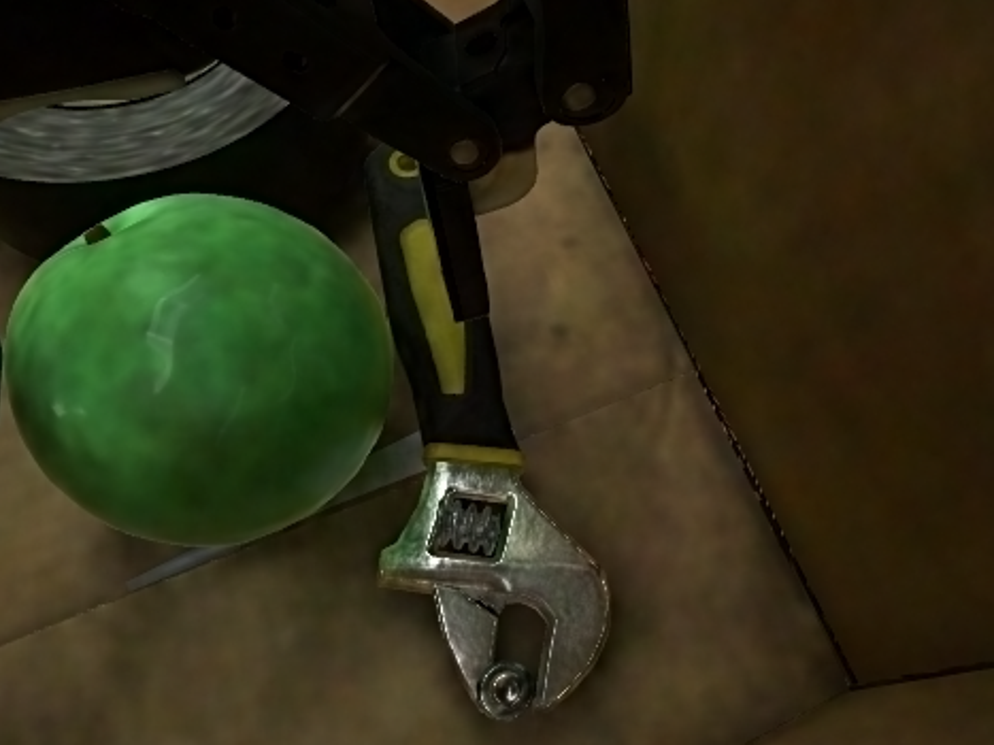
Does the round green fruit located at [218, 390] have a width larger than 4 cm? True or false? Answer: True.
